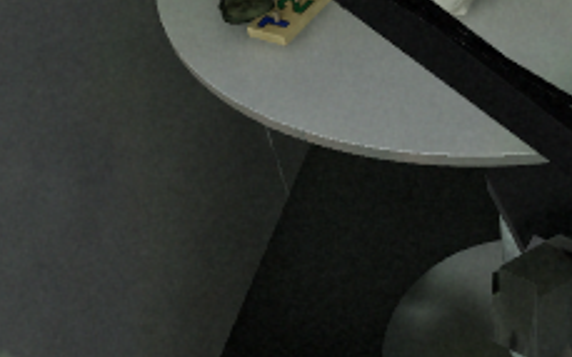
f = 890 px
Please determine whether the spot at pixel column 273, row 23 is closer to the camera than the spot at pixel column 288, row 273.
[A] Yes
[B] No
[A]
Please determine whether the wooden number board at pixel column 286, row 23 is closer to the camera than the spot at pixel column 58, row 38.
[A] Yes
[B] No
[A]
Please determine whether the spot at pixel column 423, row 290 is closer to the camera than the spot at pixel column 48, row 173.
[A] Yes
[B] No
[B]
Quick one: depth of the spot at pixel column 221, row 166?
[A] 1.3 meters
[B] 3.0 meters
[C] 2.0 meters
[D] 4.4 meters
[C]
